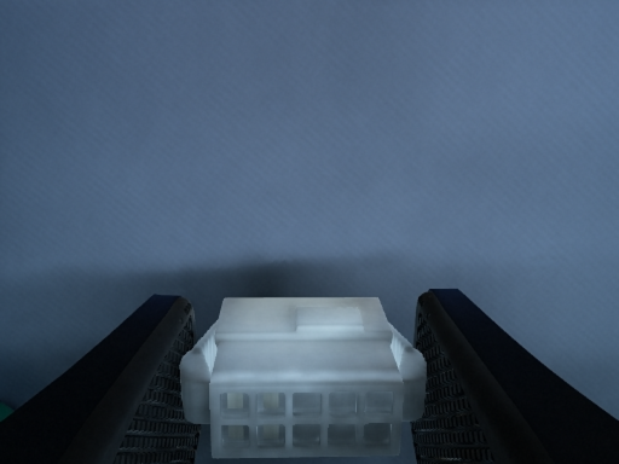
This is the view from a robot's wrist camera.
> I'm trying to figure out if the surface at column 140, row 156 or the white connector at pixel column 310, row 354 is closer to the camera. Which? Use a full sentence.
Comparing the surface at column 140, row 156 and the white connector at pixel column 310, row 354, the smaller distance from the camera belongs to the white connector at pixel column 310, row 354.
> I'm trying to figure out if the surface at column 149, row 380 or the surface at column 602, row 390 is closer to the camera. Which? Use a full sentence.
Comparing the surface at column 149, row 380 and the surface at column 602, row 390, the smaller distance from the camera belongs to the surface at column 149, row 380.
> I'm trying to figure out if the surface at column 386, row 428 or the surface at column 458, row 41 is closer to the camera. Which? Use a full sentence.
Comparing the surface at column 386, row 428 and the surface at column 458, row 41, the smaller distance from the camera belongs to the surface at column 386, row 428.
> Looking at this photo, what's the depth of the surface at column 235, row 56? Use a full sentence.
From the viewpoint of this photo, the surface at column 235, row 56 is 110 mm away.
> Give the 3D distance separating the white connector at pixel column 310, row 354 and the surface at column 235, row 56. Use a full sentence.
The actual distance between the white connector at pixel column 310, row 354 and the surface at column 235, row 56 is close to 61 mm.
> Give me the direct distance from the surface at column 149, row 380 to the surface at column 602, row 390. Use a full sentence.
Measured in 3D, the distance from the surface at column 149, row 380 to the surface at column 602, row 390 is 105 mm.
> Need depth of the surface at column 434, row 83 from the camera. Use a full sentence.
Measured from the camera, the surface at column 434, row 83 is 111 mm away.
